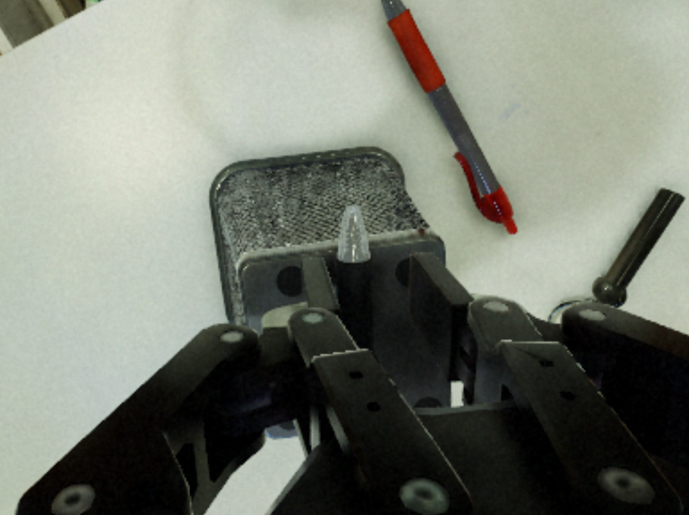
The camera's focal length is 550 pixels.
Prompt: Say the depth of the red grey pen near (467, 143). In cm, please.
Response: About 27.5 centimeters.

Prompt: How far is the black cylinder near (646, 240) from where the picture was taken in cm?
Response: About 31.1 centimeters.

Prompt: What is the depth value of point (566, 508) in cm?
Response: About 7.9 centimeters.

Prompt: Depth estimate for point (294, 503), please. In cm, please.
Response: About 7.8 centimeters.

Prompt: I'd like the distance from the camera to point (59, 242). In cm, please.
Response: About 26.2 centimeters.

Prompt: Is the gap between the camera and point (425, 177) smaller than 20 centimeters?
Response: No.

